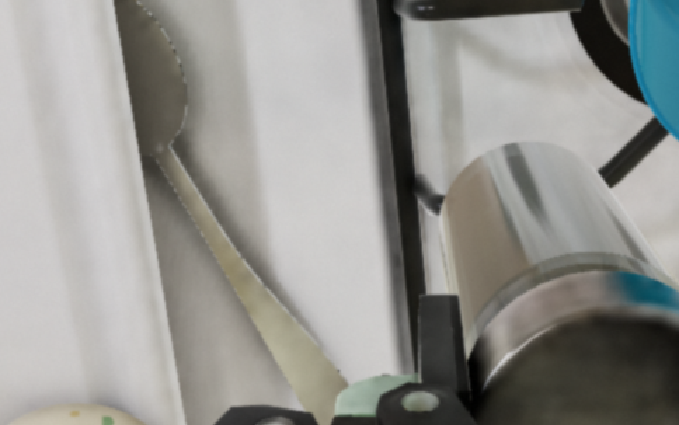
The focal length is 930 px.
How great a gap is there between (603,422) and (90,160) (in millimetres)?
164

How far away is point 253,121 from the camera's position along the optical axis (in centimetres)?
28.9

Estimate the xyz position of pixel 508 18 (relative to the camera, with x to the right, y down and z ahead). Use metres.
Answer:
(0.056, -0.064, 0.300)

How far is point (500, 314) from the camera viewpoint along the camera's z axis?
0.142m

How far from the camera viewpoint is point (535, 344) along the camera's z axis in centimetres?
12.9

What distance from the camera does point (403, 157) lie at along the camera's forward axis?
0.289m

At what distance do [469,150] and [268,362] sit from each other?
97 mm

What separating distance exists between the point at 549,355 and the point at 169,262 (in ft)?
0.634

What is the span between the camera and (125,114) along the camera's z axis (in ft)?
0.829

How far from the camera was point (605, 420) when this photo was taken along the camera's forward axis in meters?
0.133

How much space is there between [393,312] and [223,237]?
61mm

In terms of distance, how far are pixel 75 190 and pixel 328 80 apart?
0.079m

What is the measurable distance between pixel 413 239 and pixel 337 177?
3.1 centimetres

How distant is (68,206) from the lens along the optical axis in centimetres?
25.8

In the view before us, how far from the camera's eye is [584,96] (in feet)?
1.003

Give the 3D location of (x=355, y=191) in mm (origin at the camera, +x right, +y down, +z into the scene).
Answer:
(5, -7, 294)

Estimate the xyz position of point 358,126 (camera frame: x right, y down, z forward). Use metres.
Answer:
(0.006, -0.027, 0.288)

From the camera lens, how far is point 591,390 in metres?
0.131
